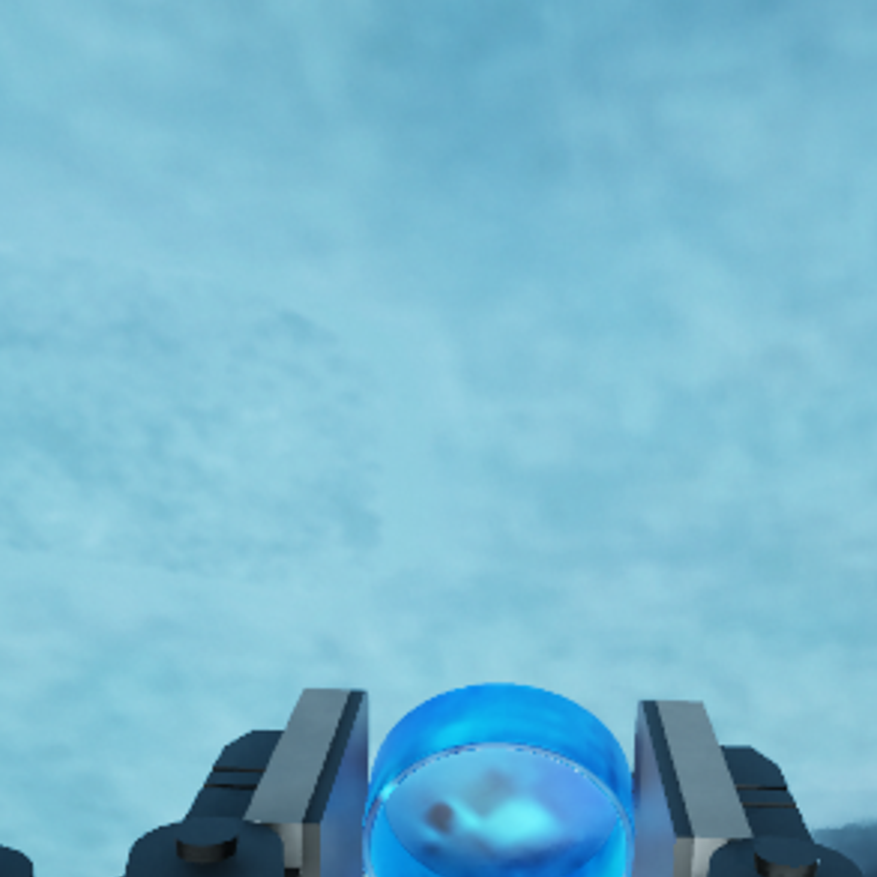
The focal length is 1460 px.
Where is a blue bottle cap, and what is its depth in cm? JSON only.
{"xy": [543, 842], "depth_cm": 16.9}
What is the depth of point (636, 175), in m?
0.230
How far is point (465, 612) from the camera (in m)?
0.299
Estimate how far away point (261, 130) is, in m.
0.227
